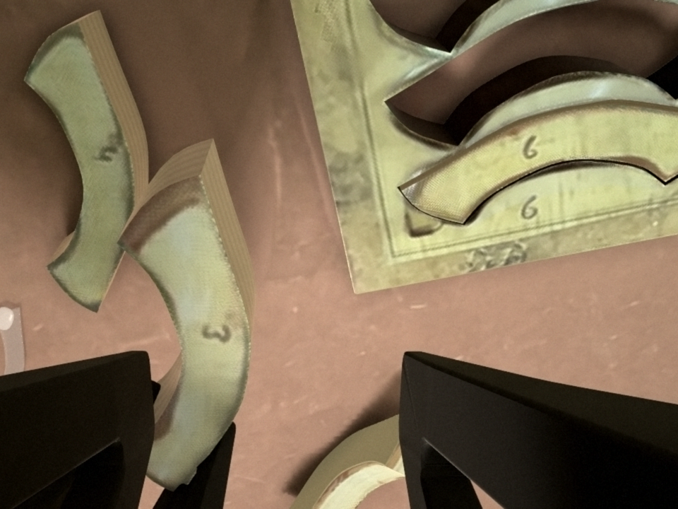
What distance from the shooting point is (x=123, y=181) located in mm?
171

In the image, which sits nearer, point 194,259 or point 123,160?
point 194,259

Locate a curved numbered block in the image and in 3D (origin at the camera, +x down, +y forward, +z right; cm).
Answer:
(204, 301), at (1.0, 12.2, -2.9)

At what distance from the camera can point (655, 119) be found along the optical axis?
0.173 metres

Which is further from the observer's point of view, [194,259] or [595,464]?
[194,259]

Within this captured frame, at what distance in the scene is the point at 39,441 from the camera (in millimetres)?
49

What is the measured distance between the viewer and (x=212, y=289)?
12.1 cm

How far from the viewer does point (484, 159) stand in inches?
6.93

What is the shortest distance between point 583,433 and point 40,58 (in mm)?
164

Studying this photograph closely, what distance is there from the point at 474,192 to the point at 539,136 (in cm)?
2.5

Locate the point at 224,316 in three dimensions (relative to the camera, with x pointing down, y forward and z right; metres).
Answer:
(0.014, 0.125, -0.026)

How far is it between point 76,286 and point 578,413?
18.5 cm

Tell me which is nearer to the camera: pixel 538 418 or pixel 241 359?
pixel 538 418

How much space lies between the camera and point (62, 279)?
188 millimetres

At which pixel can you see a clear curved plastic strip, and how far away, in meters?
(10, 334), 0.221 meters

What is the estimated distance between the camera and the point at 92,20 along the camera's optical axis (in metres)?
0.157

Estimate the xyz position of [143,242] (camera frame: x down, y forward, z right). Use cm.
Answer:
(-0.3, 11.4, -4.0)

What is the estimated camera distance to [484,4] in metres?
0.157

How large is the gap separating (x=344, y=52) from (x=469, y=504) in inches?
4.82
